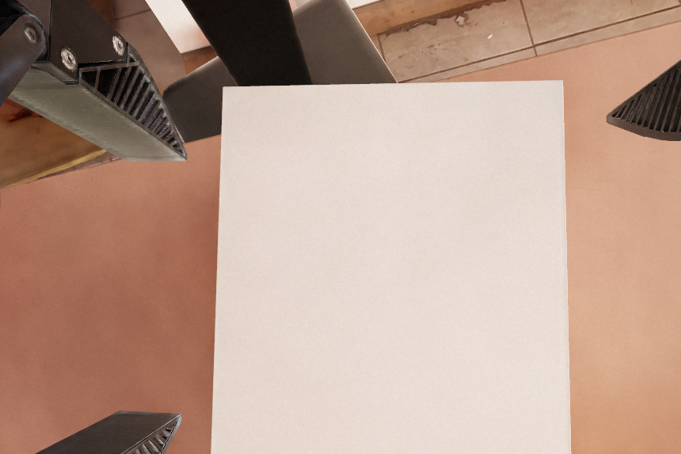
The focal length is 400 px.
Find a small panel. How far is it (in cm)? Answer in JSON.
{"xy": [454, 421], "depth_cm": 16.3}
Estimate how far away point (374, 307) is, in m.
0.168
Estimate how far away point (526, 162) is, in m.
0.167
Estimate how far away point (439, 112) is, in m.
0.171
